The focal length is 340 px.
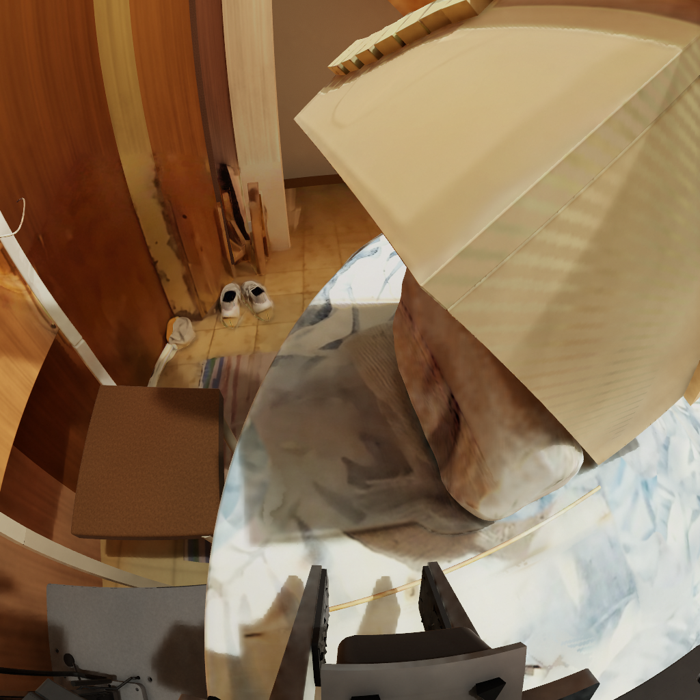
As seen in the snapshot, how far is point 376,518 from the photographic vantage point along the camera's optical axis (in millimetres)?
173

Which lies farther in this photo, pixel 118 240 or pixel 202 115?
pixel 202 115

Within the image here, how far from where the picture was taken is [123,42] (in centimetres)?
56.4

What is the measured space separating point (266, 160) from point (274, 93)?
34.2cm

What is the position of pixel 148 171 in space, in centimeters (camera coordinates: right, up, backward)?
(-67.6, 60.0, -90.7)

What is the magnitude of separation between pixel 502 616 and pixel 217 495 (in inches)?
17.94

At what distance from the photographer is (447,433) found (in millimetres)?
171

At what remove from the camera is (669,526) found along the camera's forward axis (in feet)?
0.471

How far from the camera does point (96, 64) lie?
56.6 cm

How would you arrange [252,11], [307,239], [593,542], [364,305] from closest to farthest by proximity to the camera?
[593,542], [364,305], [252,11], [307,239]

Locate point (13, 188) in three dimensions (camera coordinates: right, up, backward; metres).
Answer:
(-0.776, 0.373, -0.452)

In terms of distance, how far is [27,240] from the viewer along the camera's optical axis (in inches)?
21.08

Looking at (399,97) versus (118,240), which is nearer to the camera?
(399,97)

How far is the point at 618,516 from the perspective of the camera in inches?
6.21

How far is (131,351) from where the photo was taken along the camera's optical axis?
3.431 feet

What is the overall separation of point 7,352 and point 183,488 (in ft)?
1.262

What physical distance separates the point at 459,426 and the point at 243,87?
1689mm
